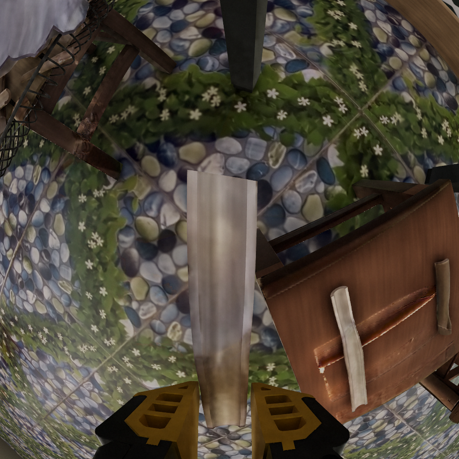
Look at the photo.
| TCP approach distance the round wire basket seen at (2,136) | 8 mm |
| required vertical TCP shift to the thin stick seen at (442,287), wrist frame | Up 26 mm |
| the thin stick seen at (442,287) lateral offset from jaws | Right 218 mm |
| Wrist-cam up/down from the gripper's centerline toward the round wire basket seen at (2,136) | Up |
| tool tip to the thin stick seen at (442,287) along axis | 59 mm |
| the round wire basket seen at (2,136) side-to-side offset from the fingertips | Left 164 mm |
